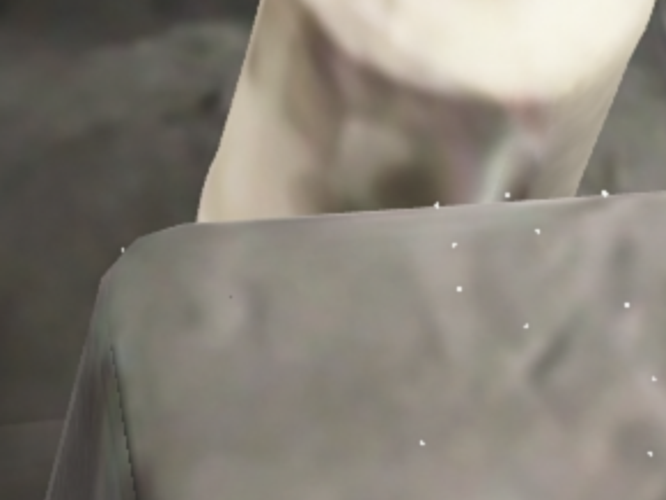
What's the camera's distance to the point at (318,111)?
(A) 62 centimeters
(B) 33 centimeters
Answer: (A) 62 centimeters
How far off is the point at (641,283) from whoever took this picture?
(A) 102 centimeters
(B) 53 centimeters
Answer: (B) 53 centimeters
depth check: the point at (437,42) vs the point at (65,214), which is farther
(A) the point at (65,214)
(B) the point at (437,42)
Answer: (A) the point at (65,214)
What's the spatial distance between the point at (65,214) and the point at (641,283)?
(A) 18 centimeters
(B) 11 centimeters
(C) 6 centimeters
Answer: (A) 18 centimeters
